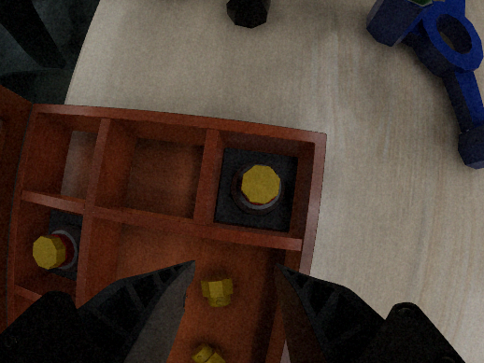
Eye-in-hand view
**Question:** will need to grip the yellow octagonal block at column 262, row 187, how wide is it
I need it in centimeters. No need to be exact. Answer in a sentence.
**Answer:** To fit around the yellow octagonal block at column 262, row 187, the fingers should spread 2 centimetres.

